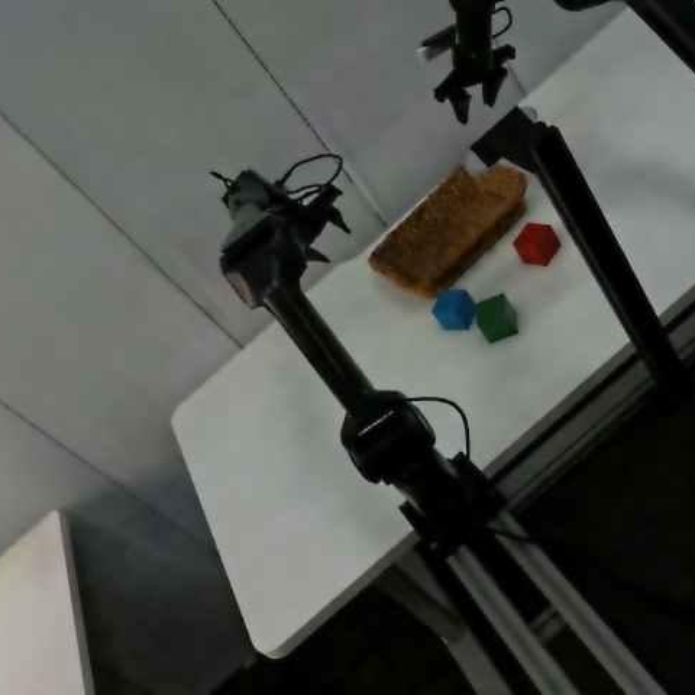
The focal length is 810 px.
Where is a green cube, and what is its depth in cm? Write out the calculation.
Location: (495, 319)
Opposite edges: (489, 298), (503, 338)
Apparent size = √((503 - 489)² + (338 - 298)²) = 42 px
True size ≈ 6.8 cm
Distance = focal length × true size / apparent size = 810 × 6.8 / 42 = 131.1 cm
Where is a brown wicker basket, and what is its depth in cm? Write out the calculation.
Location: (436, 262)
Opposite edges: (394, 285), (513, 169)
Apparent size = √((513 - 394)² + (285 - 169)²) = 166 px
True size ≈ 29.6 cm
Distance = focal length × true size / apparent size = 810 × 29.6 / 166 = 144.4 cm
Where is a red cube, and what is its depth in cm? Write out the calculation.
Location: (540, 242)
Opposite edges: (524, 261), (551, 225)
Apparent size = √((551 - 524)² + (261 - 225)²) = 45 px
True size ≈ 7.6 cm
Distance = focal length × true size / apparent size = 810 × 7.6 / 45 = 136.8 cm
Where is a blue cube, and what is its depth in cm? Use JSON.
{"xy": [453, 317], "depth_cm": 134.1}
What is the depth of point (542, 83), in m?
1.705
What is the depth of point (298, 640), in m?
1.174
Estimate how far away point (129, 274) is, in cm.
156.6
